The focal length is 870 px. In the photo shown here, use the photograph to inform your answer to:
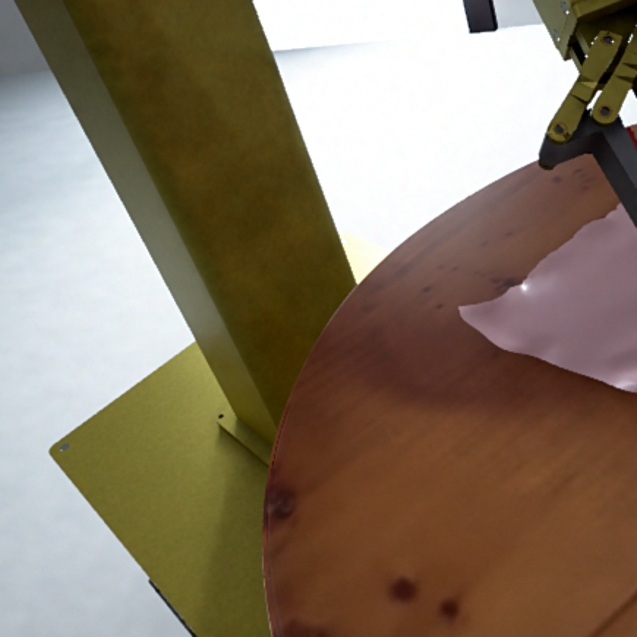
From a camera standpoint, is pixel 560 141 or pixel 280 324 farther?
pixel 280 324

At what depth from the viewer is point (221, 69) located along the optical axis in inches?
27.04

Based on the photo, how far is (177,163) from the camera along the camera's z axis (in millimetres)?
692

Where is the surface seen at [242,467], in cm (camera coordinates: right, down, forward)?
(-8.3, 16.2, 95.2)

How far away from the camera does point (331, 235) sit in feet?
2.669

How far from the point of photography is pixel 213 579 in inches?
33.45

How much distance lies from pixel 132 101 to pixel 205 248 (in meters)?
0.139

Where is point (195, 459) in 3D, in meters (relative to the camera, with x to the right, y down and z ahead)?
(-0.138, 0.158, 0.986)

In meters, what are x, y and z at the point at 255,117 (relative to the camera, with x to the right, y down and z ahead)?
(-0.052, -0.166, 0.720)

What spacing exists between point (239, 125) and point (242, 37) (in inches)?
2.73

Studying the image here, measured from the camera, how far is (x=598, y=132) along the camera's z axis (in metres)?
0.359

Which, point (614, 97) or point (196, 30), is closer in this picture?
point (614, 97)

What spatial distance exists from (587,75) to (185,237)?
0.437 m

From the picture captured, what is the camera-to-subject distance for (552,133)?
354 mm

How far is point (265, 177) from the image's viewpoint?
74.7cm

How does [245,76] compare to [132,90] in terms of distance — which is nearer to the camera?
[132,90]

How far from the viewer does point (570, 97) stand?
0.357 meters

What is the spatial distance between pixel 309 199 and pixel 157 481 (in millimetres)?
387

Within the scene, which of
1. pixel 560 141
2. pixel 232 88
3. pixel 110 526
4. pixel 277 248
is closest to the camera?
pixel 560 141

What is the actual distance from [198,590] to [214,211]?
0.370 meters

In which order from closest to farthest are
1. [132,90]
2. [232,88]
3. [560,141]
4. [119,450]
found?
1. [560,141]
2. [132,90]
3. [232,88]
4. [119,450]

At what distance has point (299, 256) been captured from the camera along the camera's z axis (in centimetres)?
79.9

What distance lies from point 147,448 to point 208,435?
0.077 m
